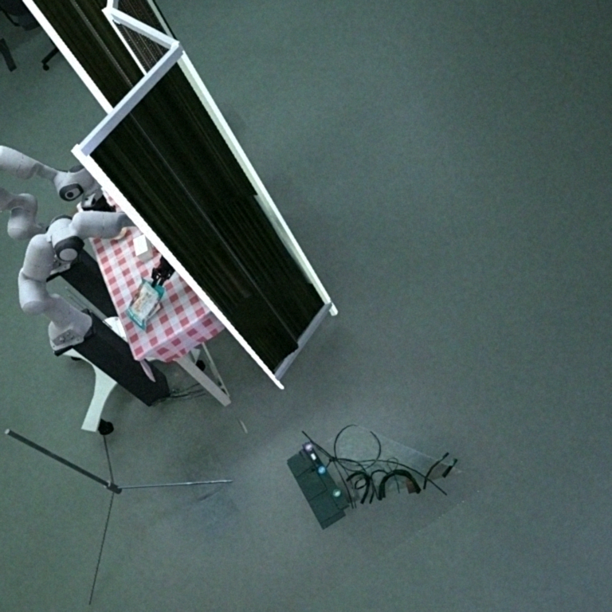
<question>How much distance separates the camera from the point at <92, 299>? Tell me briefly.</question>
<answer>Its depth is about 3.62 m.</answer>
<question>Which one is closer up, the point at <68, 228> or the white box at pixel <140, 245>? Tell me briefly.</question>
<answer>The point at <68, 228>, by the look of it.</answer>
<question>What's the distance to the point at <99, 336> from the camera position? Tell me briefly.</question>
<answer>That's 3.12 m.</answer>
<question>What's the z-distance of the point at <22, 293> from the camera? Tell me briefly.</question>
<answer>Roughly 2.79 m.</answer>
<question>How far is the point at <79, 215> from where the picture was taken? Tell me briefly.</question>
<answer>The point at <79, 215> sits about 2.65 m away.</answer>
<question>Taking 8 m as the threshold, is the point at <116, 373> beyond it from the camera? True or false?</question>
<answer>False</answer>
